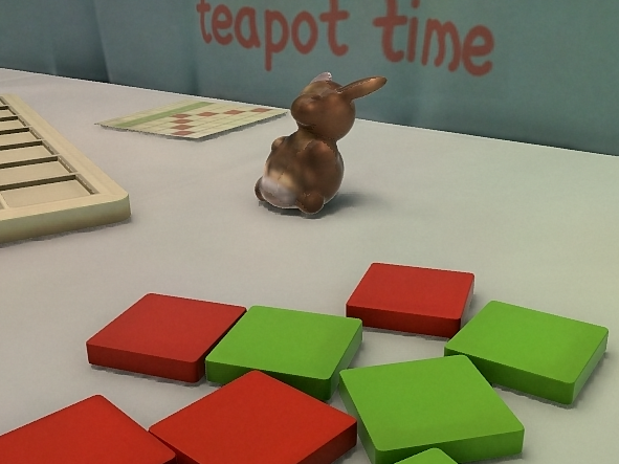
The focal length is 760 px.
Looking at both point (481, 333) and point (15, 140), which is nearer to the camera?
point (481, 333)

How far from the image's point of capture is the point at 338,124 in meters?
0.237

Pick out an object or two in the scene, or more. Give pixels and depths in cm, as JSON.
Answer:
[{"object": "green tile", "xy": [551, 340], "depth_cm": 15.1}, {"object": "red tile", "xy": [285, 432], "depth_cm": 12.4}]

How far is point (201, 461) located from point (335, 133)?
141 mm

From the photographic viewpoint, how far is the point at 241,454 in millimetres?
119

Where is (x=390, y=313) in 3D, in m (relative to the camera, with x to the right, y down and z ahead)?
(0.018, 0.018, 0.165)

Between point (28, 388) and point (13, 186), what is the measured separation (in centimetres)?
12.2

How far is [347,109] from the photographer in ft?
0.778

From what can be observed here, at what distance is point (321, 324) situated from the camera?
6.28 inches

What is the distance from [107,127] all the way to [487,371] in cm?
26.9

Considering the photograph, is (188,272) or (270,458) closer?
(270,458)

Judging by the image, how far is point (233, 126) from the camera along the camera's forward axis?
1.166 feet

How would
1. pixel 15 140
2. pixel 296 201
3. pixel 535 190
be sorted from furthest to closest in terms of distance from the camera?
1. pixel 15 140
2. pixel 535 190
3. pixel 296 201

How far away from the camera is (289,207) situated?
0.800 feet

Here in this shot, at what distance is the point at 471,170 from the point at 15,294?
0.558 feet

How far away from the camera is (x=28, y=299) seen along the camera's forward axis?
187mm

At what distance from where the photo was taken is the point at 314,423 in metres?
0.126

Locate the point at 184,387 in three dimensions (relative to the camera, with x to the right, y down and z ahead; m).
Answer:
(-0.024, 0.030, 0.148)
